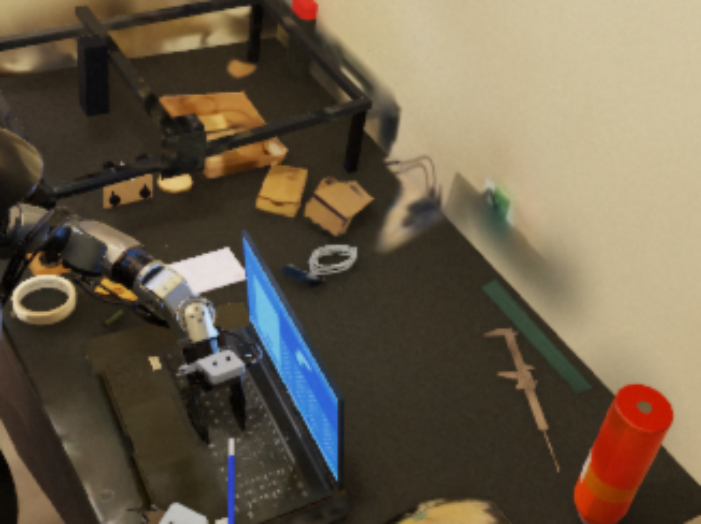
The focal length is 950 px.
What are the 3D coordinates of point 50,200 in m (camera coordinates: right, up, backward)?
(-0.472, 0.102, -1.625)

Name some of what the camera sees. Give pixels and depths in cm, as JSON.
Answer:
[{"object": "green ruler", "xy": [553, 353], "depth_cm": 173.2}, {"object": "red cylindrical bottle", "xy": [622, 428], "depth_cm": 130.0}]

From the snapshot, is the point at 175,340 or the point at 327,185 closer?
the point at 175,340

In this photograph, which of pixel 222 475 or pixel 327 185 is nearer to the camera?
pixel 222 475

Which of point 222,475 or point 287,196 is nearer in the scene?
point 222,475

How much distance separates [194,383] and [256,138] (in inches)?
21.61

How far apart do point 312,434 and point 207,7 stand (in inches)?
42.42

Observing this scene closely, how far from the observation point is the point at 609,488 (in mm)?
1374

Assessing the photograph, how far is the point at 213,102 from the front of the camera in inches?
83.86

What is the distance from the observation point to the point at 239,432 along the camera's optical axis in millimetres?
1499

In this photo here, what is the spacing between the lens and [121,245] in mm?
1457

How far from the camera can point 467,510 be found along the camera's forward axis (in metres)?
1.46

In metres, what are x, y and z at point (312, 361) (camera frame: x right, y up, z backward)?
(-0.048, -0.135, -1.348)

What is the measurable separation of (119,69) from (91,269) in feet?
1.69

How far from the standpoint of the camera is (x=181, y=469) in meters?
1.44

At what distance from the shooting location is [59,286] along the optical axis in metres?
1.72

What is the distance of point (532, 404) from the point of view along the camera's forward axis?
5.368 ft
